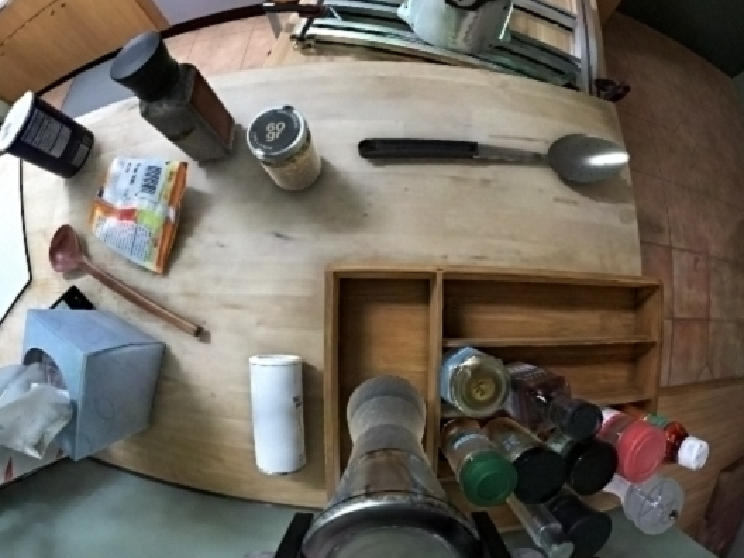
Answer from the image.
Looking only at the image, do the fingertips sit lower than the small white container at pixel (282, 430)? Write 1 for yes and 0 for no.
1.
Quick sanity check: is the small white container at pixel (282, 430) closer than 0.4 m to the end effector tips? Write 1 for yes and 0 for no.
1
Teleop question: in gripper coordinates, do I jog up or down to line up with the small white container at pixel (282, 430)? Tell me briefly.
It's down.
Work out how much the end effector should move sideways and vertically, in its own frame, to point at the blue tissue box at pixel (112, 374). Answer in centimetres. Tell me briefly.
Shift 25.8 cm left and 3.3 cm up.
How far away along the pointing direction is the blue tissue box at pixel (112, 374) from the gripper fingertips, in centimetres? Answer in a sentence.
In the gripper's forward direction, the gap from the tips to the blue tissue box at pixel (112, 374) measures 12.4 cm.
